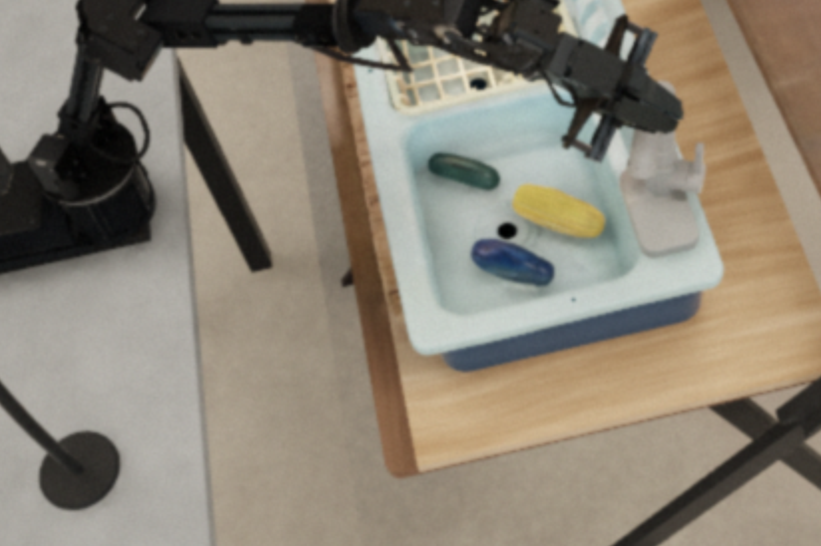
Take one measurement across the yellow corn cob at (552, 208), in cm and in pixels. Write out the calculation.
Physical size ≈ 8.4 cm
Endpoints: (516, 192), (601, 231)
Size in pixels = √((601 − 516)² + (231 − 192)²) = 94 px
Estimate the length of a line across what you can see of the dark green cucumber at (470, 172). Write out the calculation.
Physical size ≈ 7.0 cm
Endpoints: (428, 160), (499, 180)
Size in pixels = √((499 − 428)² + (180 − 160)²) = 74 px
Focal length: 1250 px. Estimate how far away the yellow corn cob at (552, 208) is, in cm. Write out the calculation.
Depth = focal length × physical size / size in pixels = 1250 × 8.4 / 94 = 111.7 cm
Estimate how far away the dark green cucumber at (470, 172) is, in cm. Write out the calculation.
Depth = focal length × physical size / size in pixels = 1250 × 7.0 / 74 = 118.2 cm
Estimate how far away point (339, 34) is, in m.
0.864
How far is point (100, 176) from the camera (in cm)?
117.4
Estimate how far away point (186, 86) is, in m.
1.639
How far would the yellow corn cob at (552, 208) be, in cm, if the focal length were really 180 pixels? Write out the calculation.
Depth = focal length × physical size / size in pixels = 180 × 8.4 / 94 = 16.1 cm
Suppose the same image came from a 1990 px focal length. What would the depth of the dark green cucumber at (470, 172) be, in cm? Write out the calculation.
Depth = focal length × physical size / size in pixels = 1990 × 7.0 / 74 = 188.2 cm
